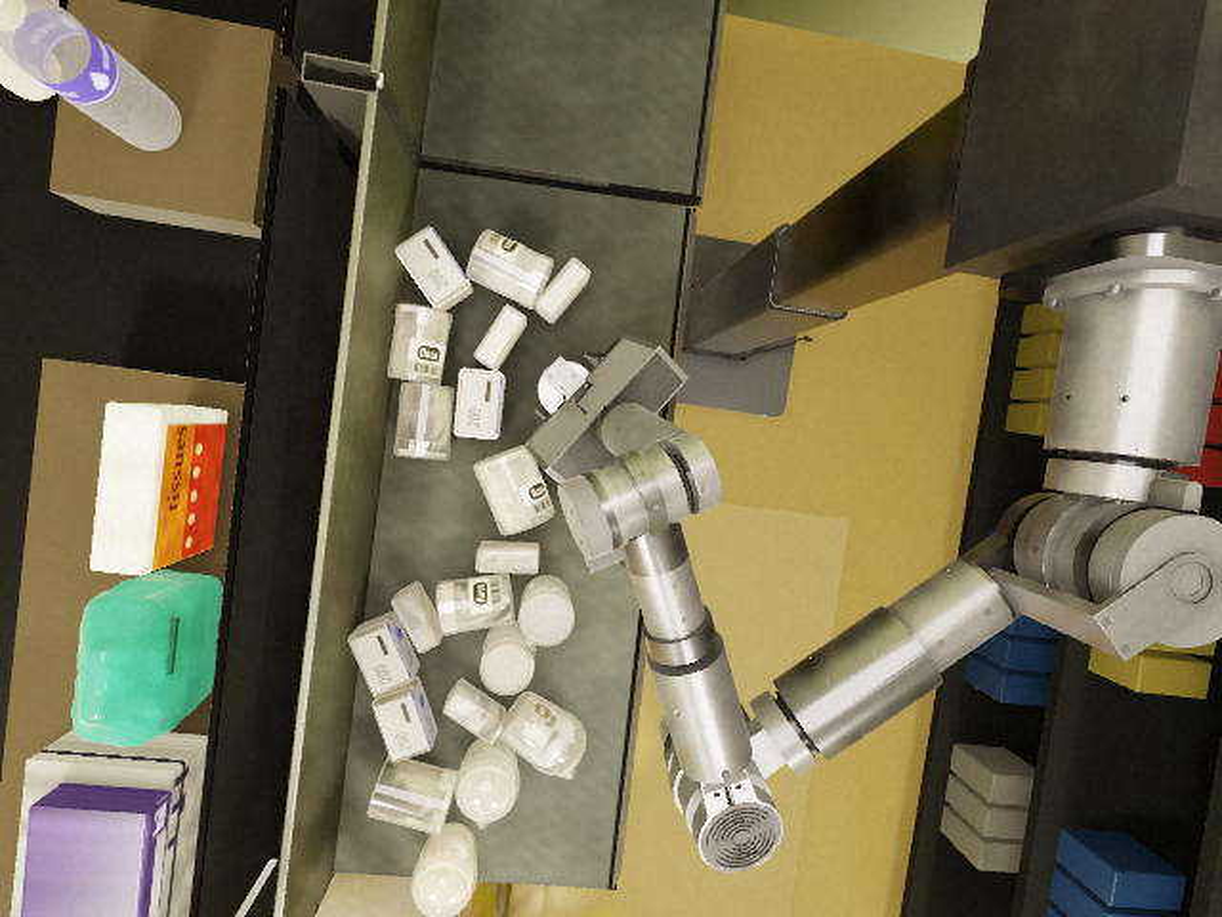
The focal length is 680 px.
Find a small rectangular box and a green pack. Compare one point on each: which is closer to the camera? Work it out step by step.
Small rectangular box: at (562, 285), depth: about 77.9 cm
Green pack: at (132, 640), depth: about 57.2 cm
Compare the depths: 57.2 < 77.9
Closer to the camera: green pack
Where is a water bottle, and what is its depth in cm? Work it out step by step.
Position in the image: (130, 113)
Edges: (73, 105), (116, 52)
Apparent size = sqrt((116 - 73)^2 + (105 - 52)^2) = 68 px
Physical size: about 5.9 cm
Depth = focal length * physical size / apparent size = 680 * 5.9 / 68 = 59.0 cm
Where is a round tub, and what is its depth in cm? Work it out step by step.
Position in the image: (411, 788)
Edges: (376, 783), (433, 800)
Apparent size = sqrt((433 - 376)^2 + (800 - 783)^2) = 59 px
Physical size: about 6.7 cm
Depth = focal length * physical size / apparent size = 680 * 6.7 / 59 = 77.2 cm
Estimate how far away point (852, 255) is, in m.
0.940
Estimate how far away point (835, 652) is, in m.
0.608
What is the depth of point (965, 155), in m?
0.678
